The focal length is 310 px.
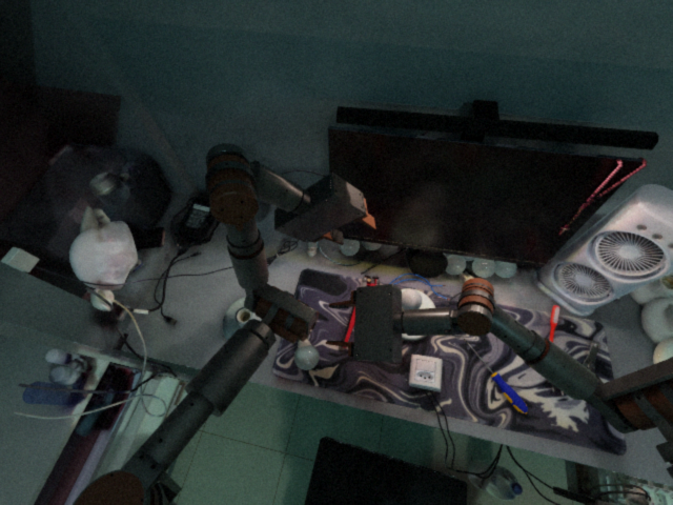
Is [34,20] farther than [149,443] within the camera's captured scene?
Yes

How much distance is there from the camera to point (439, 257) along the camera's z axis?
0.825 metres

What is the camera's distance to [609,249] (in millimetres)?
658

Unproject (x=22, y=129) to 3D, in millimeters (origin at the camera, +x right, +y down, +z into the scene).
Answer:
(-787, -307, 785)

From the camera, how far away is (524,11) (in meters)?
0.445

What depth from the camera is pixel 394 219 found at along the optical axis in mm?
747

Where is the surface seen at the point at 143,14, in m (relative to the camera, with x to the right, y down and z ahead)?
(-0.350, -0.432, 0.569)

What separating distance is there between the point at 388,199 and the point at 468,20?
334 mm

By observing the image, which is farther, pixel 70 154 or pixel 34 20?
pixel 70 154

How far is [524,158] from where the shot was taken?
22.01 inches

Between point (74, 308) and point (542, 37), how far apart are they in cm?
100.3

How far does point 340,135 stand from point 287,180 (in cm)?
17.6

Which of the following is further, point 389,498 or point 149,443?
point 389,498

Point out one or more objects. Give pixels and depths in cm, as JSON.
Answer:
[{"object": "white double fan", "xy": [631, 257], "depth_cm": 63.7}, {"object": "white bag", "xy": [99, 242], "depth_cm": 72.3}, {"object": "black monitor", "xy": [544, 185], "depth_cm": 59.6}]

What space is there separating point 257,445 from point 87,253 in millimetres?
1072

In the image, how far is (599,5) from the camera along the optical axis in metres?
0.422

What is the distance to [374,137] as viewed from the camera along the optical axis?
58.1cm

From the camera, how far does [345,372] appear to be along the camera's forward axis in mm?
765
